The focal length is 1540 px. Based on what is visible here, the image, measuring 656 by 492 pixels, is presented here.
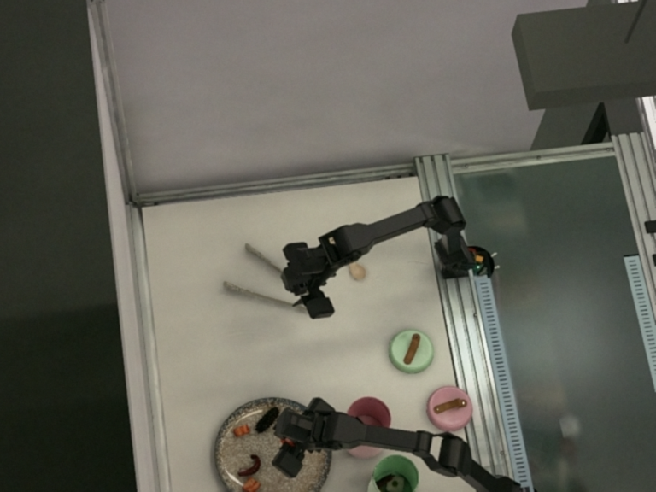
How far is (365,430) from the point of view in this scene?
326.6cm

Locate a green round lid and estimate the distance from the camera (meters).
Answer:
[402, 354], 3.714 meters

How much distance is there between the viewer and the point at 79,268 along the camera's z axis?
4.591 m

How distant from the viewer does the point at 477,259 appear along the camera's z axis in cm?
384.5

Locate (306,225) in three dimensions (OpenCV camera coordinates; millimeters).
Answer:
(-55, -52, 3854)

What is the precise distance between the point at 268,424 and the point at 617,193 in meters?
1.085

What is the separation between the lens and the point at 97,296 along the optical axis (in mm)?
4560

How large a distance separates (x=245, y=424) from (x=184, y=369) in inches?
7.97

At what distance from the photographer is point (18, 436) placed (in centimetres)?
438.7

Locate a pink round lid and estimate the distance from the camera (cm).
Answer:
(441, 407), 366.4 cm

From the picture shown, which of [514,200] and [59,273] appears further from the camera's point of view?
[59,273]

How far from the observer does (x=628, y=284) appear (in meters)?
3.836

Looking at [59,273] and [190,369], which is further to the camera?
[59,273]

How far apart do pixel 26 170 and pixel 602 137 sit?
1735 mm

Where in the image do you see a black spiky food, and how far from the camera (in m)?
[265, 424], 3.619 m

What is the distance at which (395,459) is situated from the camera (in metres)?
3.509

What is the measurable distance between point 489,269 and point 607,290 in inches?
11.76

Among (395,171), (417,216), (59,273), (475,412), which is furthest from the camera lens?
(59,273)

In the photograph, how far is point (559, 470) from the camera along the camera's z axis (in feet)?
11.962

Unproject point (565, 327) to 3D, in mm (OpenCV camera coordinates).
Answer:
(585, 201, 3785)
